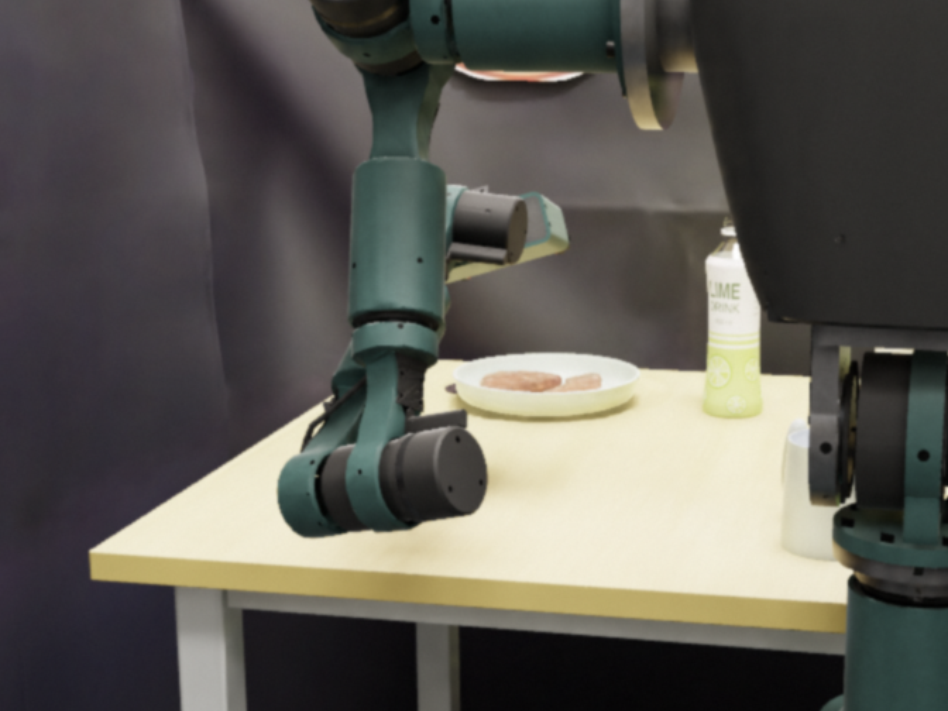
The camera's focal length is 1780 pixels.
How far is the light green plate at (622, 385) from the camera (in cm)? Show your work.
Physical size ≈ 19.8 cm
Opposite edges: (455, 384), (637, 384)
Size in the image = 637 - 455 = 182 px
Distance = focal length × physical size / size in the image = 1780 × 19.8 / 182 = 193.6 cm
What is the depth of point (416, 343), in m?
1.202
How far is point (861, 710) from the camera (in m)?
1.232
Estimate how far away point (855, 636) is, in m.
1.229
